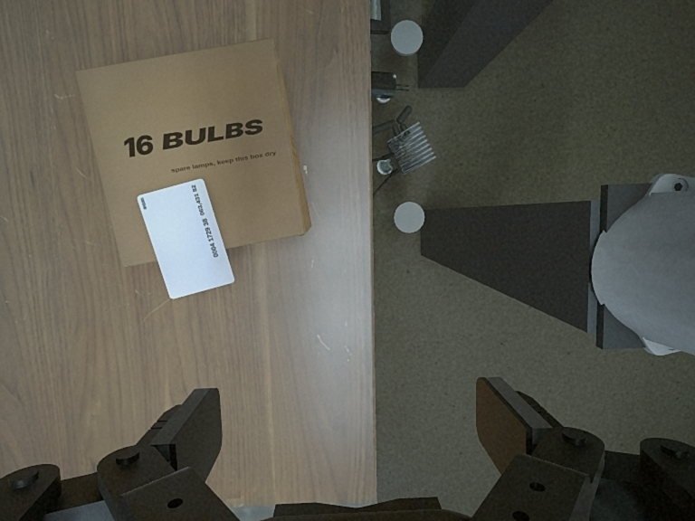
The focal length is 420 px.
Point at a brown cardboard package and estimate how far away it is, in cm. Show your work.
Position in the image: (138, 145)
Opposite edges: (98, 169), (294, 134)
Apparent size = √((294 − 98)² + (169 − 134)²) = 199 px
Real size ≈ 15.4 cm
Depth = focal length × real size / apparent size = 420 × 15.4 / 199 = 32.5 cm
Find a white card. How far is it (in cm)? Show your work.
Position in the image: (206, 265)
Opposite edges: (169, 187), (202, 291)
Apparent size = √((202 − 169)² + (291 − 187)²) = 109 px
Real size ≈ 8.5 cm
Depth = focal length × real size / apparent size = 420 × 8.5 / 109 = 32.8 cm
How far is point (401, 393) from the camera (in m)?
1.356
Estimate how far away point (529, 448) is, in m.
0.104
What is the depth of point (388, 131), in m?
1.265
